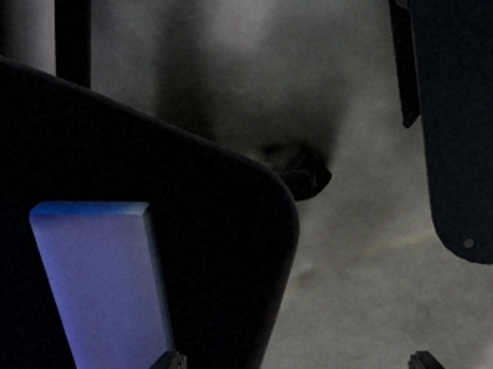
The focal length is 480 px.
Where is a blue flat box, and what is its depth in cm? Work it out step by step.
Position in the image: (108, 310)
Opposite edges: (59, 314), (163, 280)
Apparent span = √((163 - 59)² + (314 - 280)²) = 109 px
Physical span ≈ 6.1 cm
Distance = focal length · physical span / apparent span = 480 · 6.1 / 109 = 26.9 cm
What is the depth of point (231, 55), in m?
0.654
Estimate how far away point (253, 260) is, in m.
0.263
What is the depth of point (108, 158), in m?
0.240
